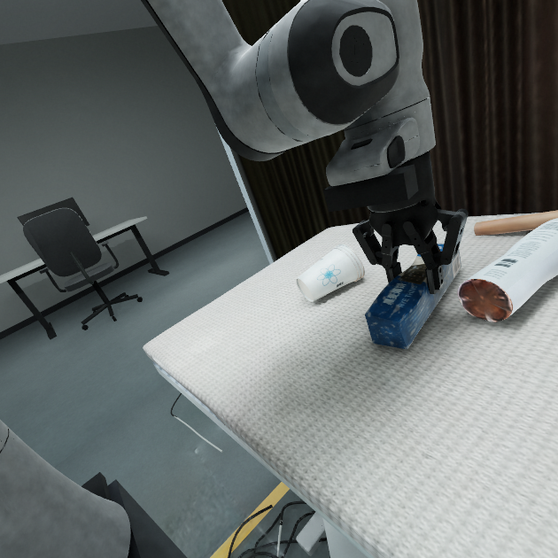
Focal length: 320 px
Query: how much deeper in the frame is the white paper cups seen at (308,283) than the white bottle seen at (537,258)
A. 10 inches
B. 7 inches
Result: B
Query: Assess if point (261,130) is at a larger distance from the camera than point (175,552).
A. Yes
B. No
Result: B
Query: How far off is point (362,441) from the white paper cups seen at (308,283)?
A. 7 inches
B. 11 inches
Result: B
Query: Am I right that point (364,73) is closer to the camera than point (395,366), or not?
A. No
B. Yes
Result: B
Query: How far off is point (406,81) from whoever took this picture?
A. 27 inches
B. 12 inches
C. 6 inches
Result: B
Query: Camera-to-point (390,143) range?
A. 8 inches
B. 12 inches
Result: B
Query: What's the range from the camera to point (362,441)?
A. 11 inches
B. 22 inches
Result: A
